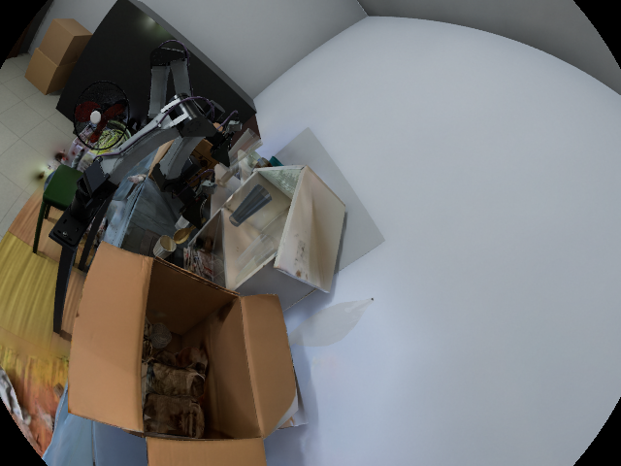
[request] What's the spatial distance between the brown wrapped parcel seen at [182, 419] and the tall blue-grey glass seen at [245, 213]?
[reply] 70.2 cm
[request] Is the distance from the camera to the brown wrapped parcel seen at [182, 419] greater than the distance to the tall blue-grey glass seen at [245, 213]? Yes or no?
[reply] no
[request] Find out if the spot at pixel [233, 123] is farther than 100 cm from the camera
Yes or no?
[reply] no
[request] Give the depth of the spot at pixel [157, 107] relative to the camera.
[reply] 66.1 cm
